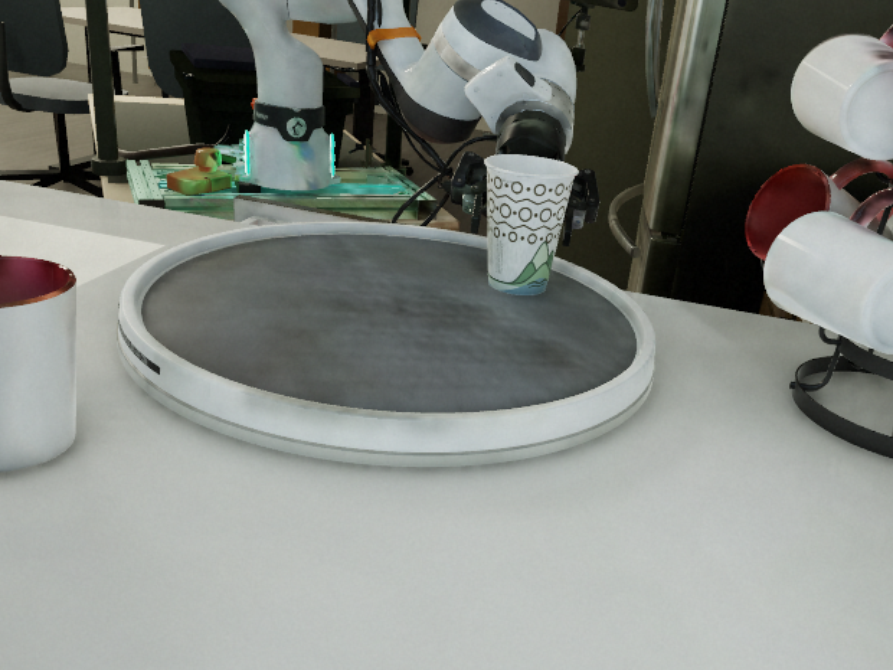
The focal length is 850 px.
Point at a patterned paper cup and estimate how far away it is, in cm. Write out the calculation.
Location: (532, 196)
Edges: (531, 155), (531, 295)
Span in pixels = 295 − 155 = 140 px
Actual span ≈ 14.1 cm
Distance = focal length × actual span / span in pixels = 850 × 14.1 / 140 = 85.6 cm
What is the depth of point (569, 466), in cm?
60.2
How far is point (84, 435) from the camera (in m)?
0.554
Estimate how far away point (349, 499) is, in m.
0.530
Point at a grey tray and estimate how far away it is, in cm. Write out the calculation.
Location: (202, 342)
Edges: (116, 325), (655, 363)
Span in pixels = √((655 − 116)² + (363 − 325)²) = 540 px
Actual span ≈ 41.2 cm
Distance = focal length × actual span / span in pixels = 850 × 41.2 / 540 = 64.9 cm
